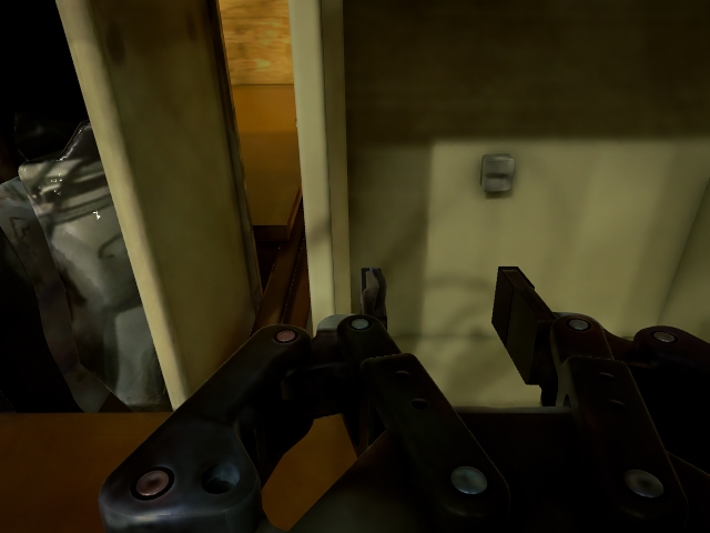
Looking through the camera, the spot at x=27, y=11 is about 29 cm away.
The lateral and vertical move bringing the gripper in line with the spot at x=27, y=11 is 22 cm left and 10 cm up.
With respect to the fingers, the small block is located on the right.
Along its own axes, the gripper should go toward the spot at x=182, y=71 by 12 cm left and 7 cm up.
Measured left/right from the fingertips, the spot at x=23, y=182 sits 20 cm left.
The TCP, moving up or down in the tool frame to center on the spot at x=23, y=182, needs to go 2 cm up.
